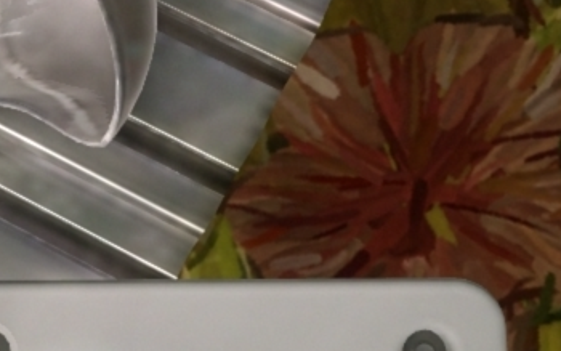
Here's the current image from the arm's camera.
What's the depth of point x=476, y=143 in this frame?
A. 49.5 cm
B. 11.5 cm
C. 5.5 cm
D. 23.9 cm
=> D. 23.9 cm
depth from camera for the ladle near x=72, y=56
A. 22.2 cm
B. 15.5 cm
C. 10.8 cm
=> A. 22.2 cm
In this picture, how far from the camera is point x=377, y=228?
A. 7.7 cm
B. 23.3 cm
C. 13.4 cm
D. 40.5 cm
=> B. 23.3 cm
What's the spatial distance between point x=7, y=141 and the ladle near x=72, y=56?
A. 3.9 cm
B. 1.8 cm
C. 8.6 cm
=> A. 3.9 cm
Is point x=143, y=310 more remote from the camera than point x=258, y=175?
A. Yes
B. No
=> B. No
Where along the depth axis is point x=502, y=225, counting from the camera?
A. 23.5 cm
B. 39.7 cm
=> A. 23.5 cm
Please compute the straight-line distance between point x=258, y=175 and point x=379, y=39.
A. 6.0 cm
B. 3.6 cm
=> A. 6.0 cm
